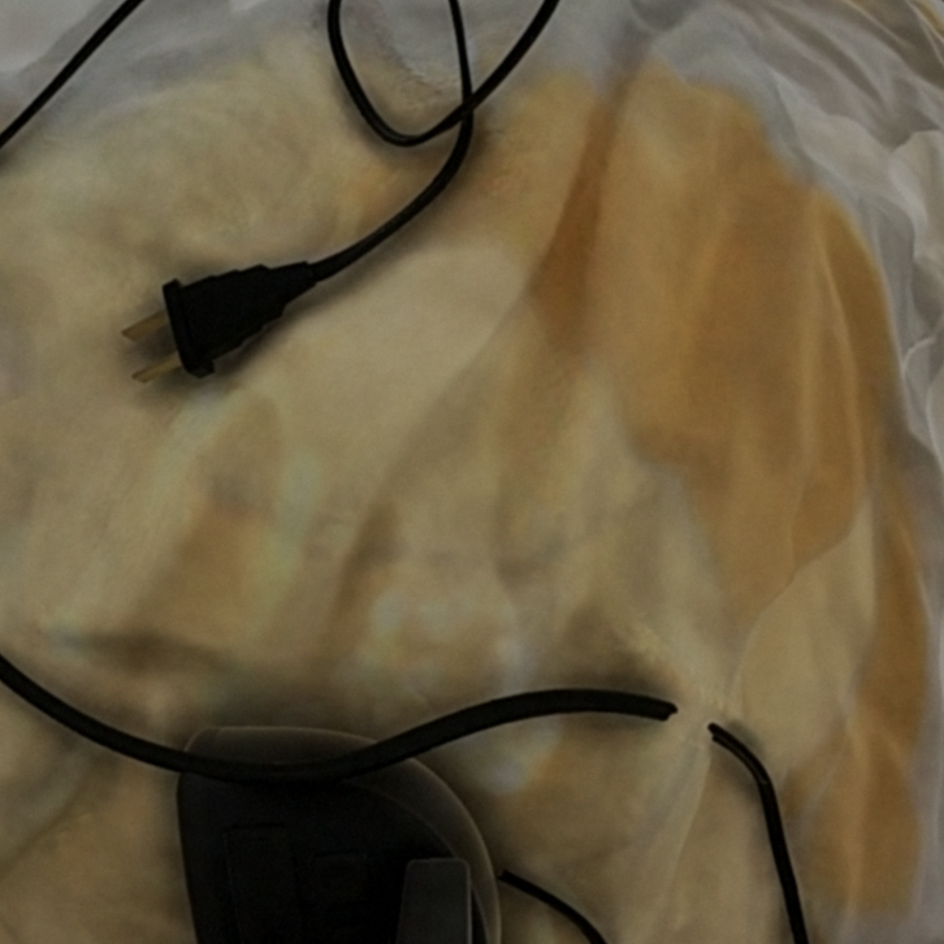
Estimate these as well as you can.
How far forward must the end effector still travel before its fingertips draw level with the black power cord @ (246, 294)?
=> about 5.5 cm
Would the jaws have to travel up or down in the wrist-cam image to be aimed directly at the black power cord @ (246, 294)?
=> up
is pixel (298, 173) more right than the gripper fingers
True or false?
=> false
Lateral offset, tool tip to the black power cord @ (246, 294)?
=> left 4.8 cm
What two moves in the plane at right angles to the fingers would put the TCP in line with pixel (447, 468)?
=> right 0.0 cm; up 7.1 cm
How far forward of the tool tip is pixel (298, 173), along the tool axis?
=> about 8.8 cm
